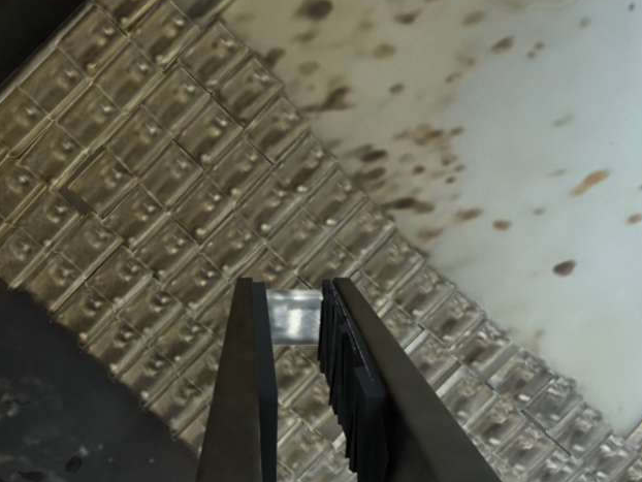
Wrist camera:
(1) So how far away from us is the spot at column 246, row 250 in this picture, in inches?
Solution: 6.0 in
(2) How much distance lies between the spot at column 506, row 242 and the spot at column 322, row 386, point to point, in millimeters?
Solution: 73 mm
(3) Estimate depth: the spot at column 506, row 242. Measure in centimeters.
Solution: 16.9 cm
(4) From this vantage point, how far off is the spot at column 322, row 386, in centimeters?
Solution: 16.6 cm
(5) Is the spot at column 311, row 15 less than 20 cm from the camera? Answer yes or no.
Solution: yes
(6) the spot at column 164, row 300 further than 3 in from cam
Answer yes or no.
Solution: yes
